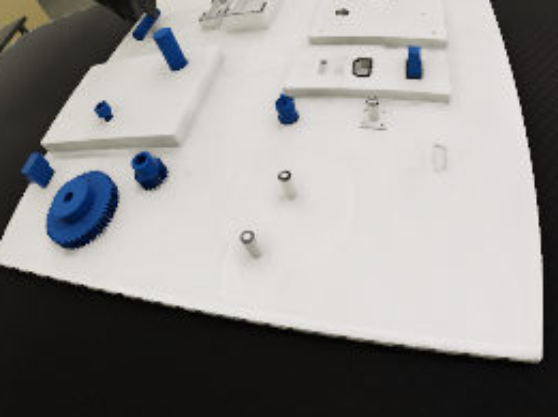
> Report the depth value at the white task board @ 441,195. (in centimeters) Format: JSON
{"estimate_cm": 20.8}
> Compute the depth of the large blue gear @ 71,225 in camera coordinates. (in centimeters) Format: JSON
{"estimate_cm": 24.7}
> What distance is the spot at 347,373 from the camera at (centimeters)? Format: JSON
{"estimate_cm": 17.5}
> Find the depth of the spot at 338,334. (in centimeters) Format: JSON
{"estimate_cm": 18.0}
> Which is nearest the camera out of the spot at 210,253 and the spot at 274,131? Format: JSON
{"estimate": "spot at 210,253"}
